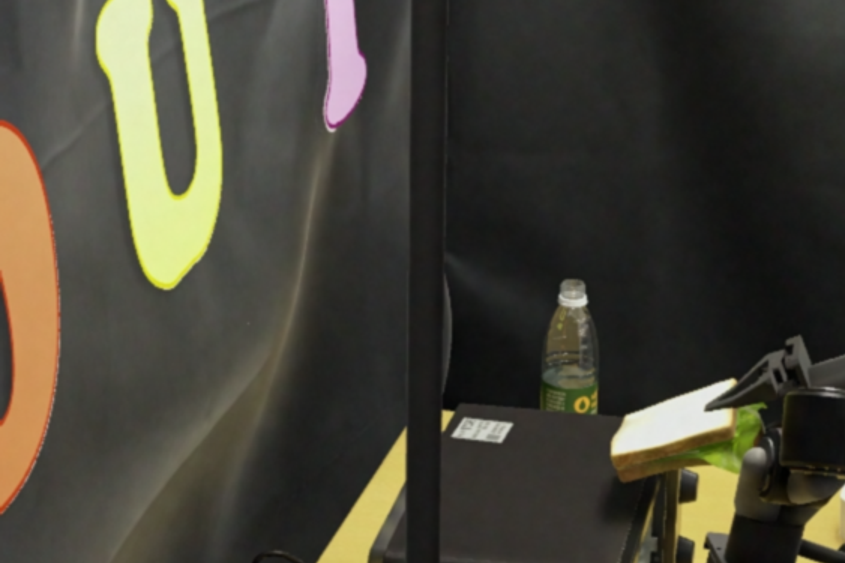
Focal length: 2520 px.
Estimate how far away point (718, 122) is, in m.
3.289
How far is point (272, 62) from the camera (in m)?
2.667
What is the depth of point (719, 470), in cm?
288.4
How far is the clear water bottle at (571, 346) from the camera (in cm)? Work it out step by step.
Actual size ≈ 6.1 cm
Edges: (543, 345), (598, 347)
Apparent size = √((598 − 543)² + (347 − 345)²) = 55 px
Depth = focal length × actual size / apparent size = 2520 × 6.1 / 55 = 279.5 cm
